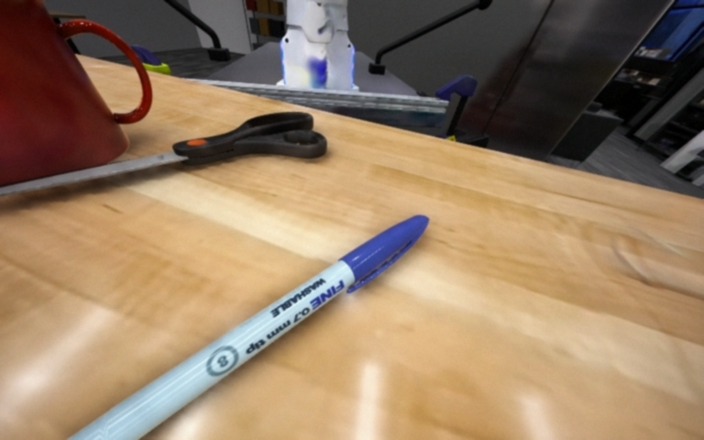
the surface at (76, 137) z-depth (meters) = 0.119
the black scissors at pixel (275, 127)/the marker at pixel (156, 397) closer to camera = marker
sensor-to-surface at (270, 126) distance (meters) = 0.168
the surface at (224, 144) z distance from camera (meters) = 0.143
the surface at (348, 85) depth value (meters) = 0.460
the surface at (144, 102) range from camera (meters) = 0.146
